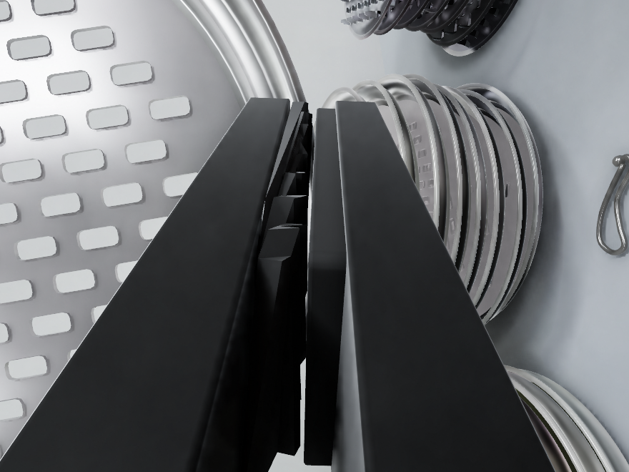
Prompt: Checking: how far is the toothed disc near column 373, row 23 from the point at column 76, row 310 in centimeters?
Response: 25.1 cm.

Prompt: Which sits in front relative to the camera, the point at column 253, row 245 or the toothed disc near column 373, row 23?
Response: The point at column 253, row 245.

Prompt: Let me know the depth of the point at column 537, row 266. I need it in centimeters.
Response: 23.7 cm.

Prompt: From the camera, how far is the point at column 519, row 13 in centimeters?
Response: 25.6 cm.

Prompt: Who's farther from the camera here, the point at column 256, row 223 or the point at column 478, row 60?
Response: The point at column 478, row 60.

Prompt: Depth of the point at column 76, row 310 from the viewer in centimeters?
Response: 9.4 cm.

Prompt: What's the camera depth reading for the point at column 566, row 362 in centimeters?
Response: 21.7 cm.

